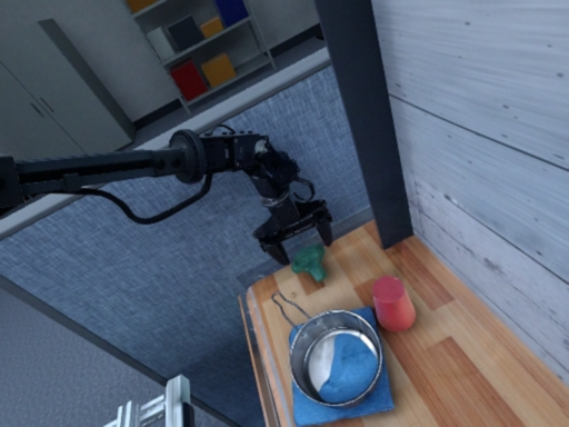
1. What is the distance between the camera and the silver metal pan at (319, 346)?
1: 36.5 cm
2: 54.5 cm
1
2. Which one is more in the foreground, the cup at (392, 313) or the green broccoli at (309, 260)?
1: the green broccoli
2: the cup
2
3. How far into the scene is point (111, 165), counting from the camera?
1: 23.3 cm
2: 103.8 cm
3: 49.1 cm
1
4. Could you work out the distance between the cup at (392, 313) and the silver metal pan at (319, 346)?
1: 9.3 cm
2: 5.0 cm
1
